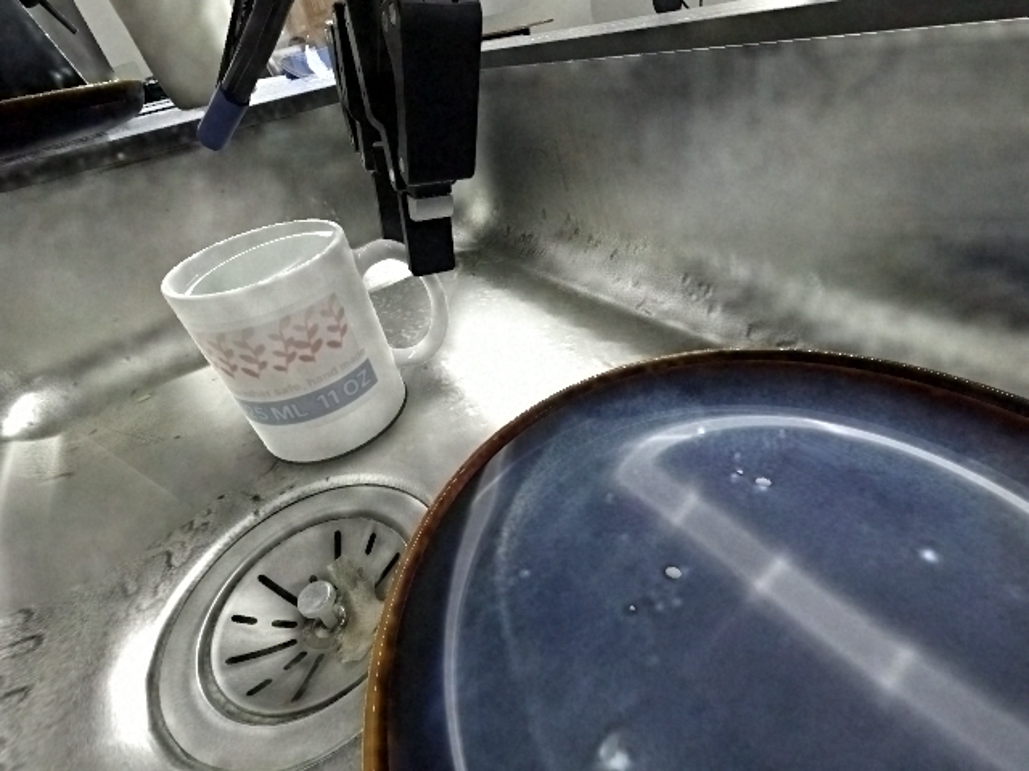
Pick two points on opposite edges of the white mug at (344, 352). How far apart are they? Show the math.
True span ~ 12.0 cm
Opposite edges: (262, 228), (392, 423)
Span in the image = sqrt((392 - 262)**2 + (423 - 228)**2) = 234 px
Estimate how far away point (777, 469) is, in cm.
17.3
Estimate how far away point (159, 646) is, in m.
0.19
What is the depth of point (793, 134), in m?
0.22
